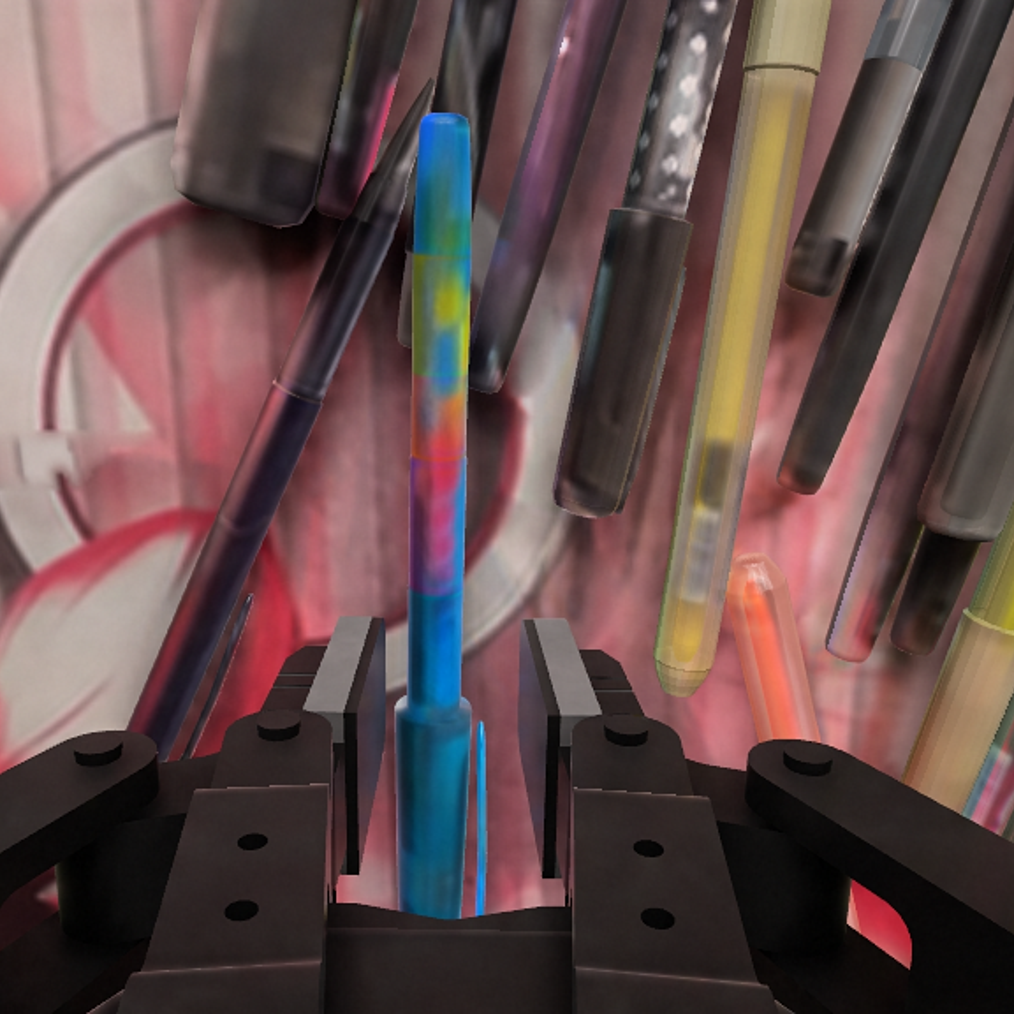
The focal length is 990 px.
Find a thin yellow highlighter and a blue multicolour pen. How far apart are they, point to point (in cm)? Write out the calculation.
Thin yellow highlighter: at (698, 521), depth ≈ 16.1 cm
Blue multicolour pen: at (442, 708), depth ≈ 16.7 cm
Gap in the image plane ≈ 5.2 cm
Depth gap = 16.7 - 16.1 = 0.6 cm
Total distance = sqrt(gap in the image plane^2 + depth gap^2) = sqrt(5.2^2 + 0.6^2) = 5.2 cm
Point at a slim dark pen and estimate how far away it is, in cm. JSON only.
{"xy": [553, 164], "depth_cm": 14.9}
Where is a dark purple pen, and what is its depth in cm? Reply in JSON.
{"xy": [324, 344], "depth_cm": 15.6}
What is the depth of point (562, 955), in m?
0.077
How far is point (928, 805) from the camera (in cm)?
9.7
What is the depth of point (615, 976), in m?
0.063
